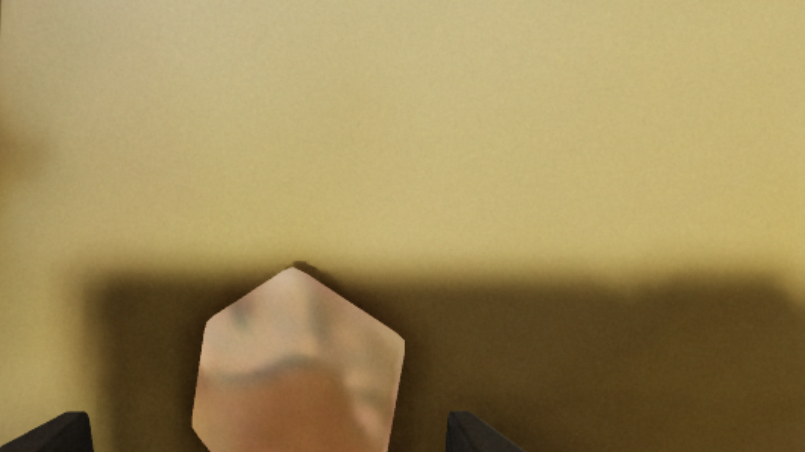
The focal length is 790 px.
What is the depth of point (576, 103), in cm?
9.7
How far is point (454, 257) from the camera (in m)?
0.105
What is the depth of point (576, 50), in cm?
9.5
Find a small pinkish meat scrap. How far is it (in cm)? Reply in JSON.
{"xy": [273, 364], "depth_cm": 10.5}
